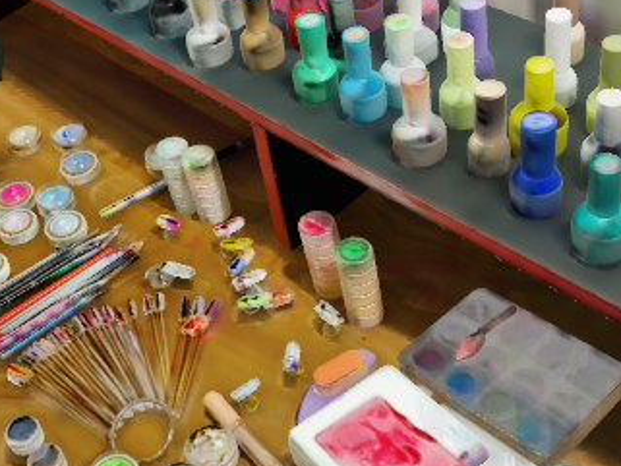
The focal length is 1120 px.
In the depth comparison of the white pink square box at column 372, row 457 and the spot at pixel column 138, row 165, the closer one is the white pink square box at column 372, row 457.
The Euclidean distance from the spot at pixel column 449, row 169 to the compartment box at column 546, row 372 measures 0.165 m.
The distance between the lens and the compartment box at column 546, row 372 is 0.827 m.
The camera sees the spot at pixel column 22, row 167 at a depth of 1.113 m.
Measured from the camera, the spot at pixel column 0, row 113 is 1.183 m away.
